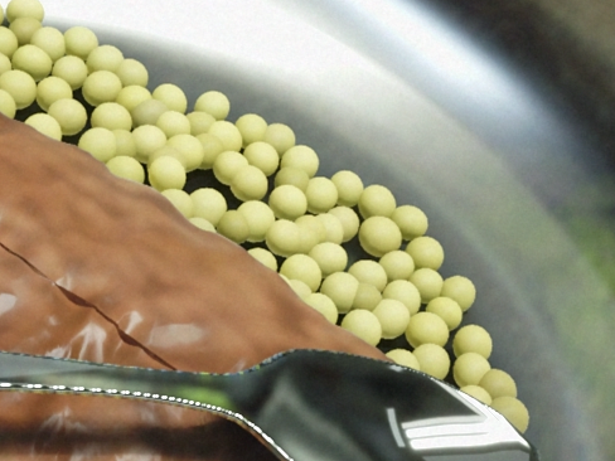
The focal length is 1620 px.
(1) what's the real distance pixel (164, 131) to pixel (541, 263)
Tell me briefly.
Solution: ~7.1 cm
(2) What's the distance to pixel (102, 10) from the camera position? Tell me briefly.
Solution: 30.9 cm.
(3) I want to know how far pixel (164, 131) is from the camera. Tell me briefly.
Solution: Approximately 28.9 cm.
(4) Find which of pixel (441, 19) and pixel (395, 442) lies farther from the camera. Answer in a sentence.
Solution: It's pixel (441, 19).
(5) Let me know the depth of pixel (90, 166). Tell me briefly.
Solution: Around 25.5 cm.
